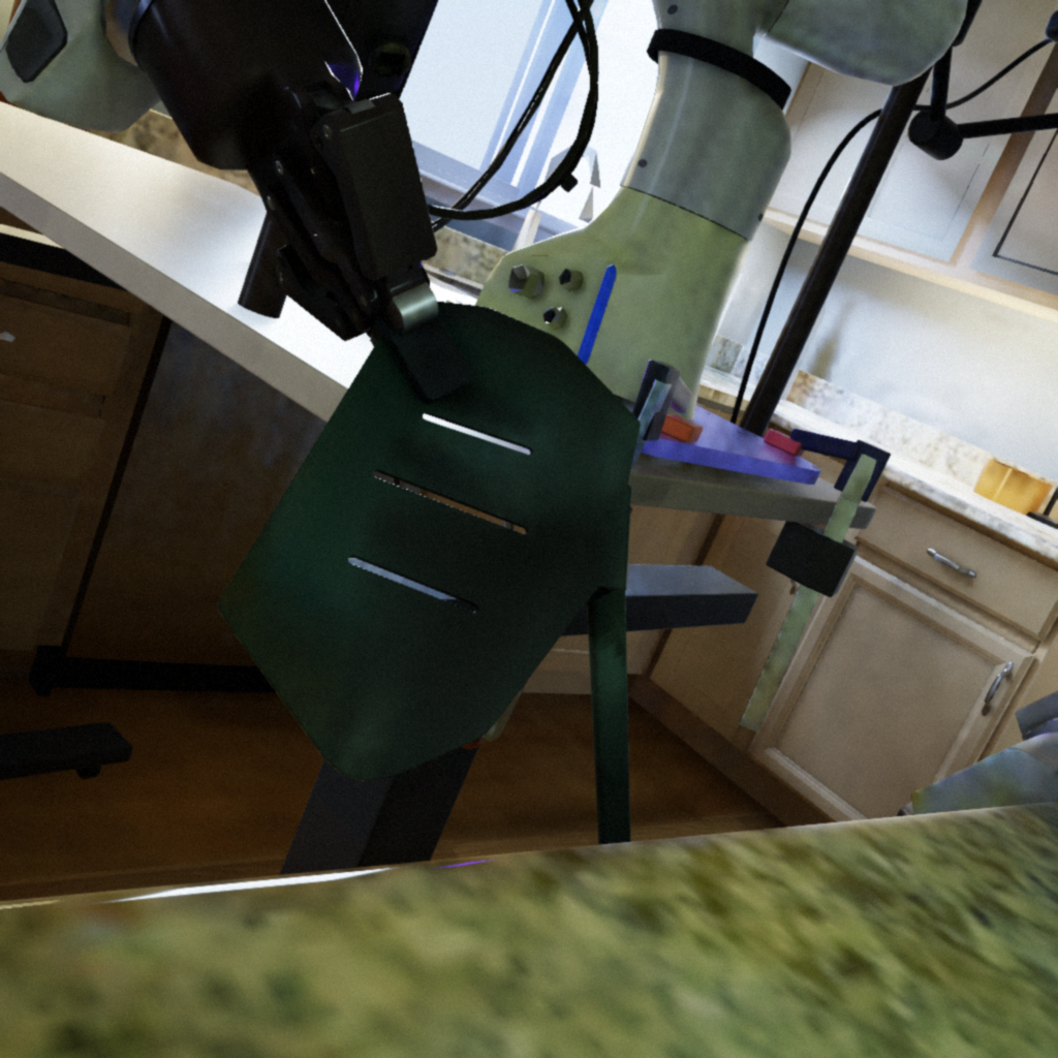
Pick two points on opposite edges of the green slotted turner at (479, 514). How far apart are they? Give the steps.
Physical size ≈ 18.0 cm
Edge pixels: (411, 768), (531, 325)
Size in pixels = √((531 - 411)² + (768 - 325)²) = 459 px
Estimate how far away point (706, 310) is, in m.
0.830
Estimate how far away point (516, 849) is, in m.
2.144
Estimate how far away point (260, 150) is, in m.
0.438
